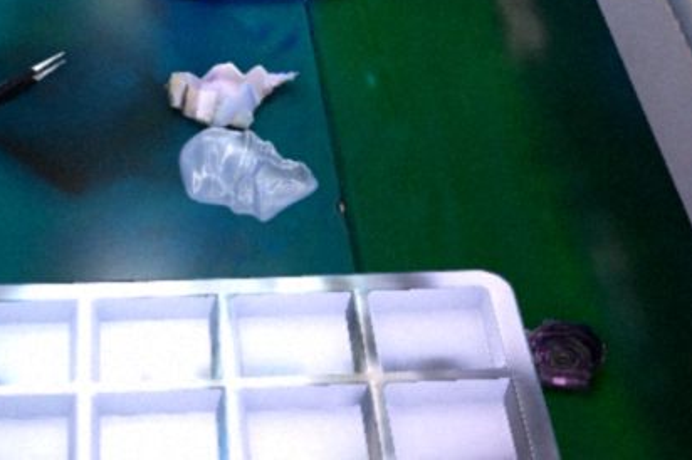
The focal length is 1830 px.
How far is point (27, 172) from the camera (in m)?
1.16
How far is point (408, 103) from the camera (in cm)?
123.1
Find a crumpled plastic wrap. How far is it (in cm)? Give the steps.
Pixel: (262, 173)
Opposite edges: (179, 152), (310, 193)
Apparent span = √((310 − 179)² + (193 − 152)²) = 137 px
Actual span ≈ 9.0 cm
Depth = focal length × actual span / apparent span = 1830 × 9.0 / 137 = 120.2 cm
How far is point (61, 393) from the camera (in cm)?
70.8
